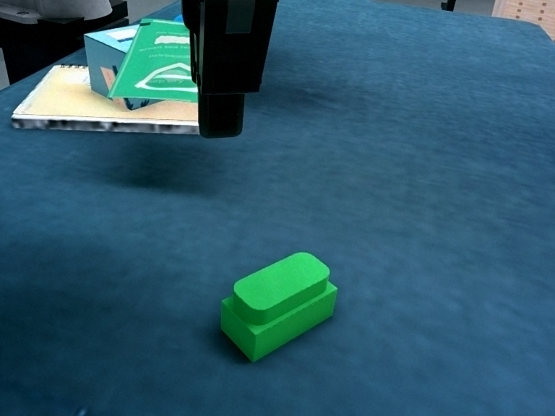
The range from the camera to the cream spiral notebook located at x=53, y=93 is 55.3 cm.
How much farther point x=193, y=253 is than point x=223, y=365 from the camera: 7.9 cm.
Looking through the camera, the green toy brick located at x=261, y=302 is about 28.3 cm away.
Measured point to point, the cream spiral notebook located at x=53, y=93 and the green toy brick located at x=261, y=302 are 39.5 cm apart.
